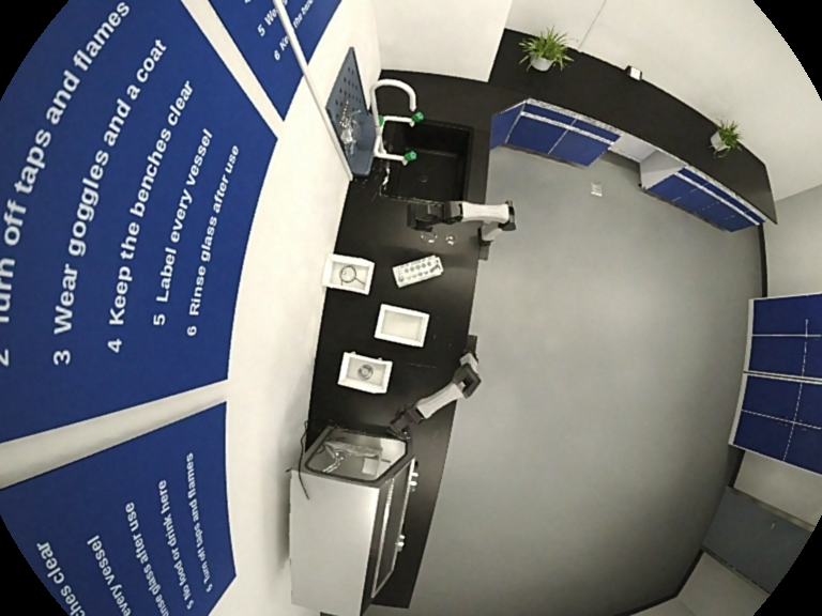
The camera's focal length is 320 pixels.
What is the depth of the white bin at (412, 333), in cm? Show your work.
Real size ≈ 23.0 cm
Edge pixels: (378, 320), (425, 330)
Size in the image = √((425 − 378)² + (330 − 320)²) = 48 px
Distance = focal length × real size / size in the image = 320 × 23.0 / 48 = 153.3 cm
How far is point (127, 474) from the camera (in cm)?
33.6
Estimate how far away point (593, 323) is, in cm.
233.0
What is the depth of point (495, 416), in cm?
229.7
